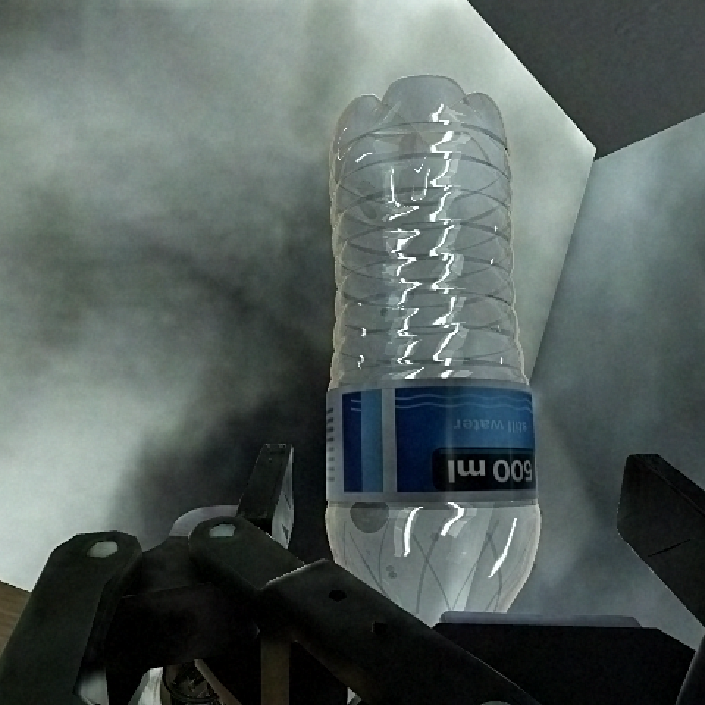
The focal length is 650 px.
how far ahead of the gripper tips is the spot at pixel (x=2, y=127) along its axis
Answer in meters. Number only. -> 0.035
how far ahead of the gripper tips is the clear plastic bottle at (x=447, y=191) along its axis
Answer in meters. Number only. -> 0.042
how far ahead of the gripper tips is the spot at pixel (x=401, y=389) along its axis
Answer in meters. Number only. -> 0.014
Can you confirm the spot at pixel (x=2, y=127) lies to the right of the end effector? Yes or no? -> no
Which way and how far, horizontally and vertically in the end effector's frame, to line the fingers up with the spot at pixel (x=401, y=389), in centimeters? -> 1.2 to the left, 1.5 up
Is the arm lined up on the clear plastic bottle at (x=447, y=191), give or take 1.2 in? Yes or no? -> no
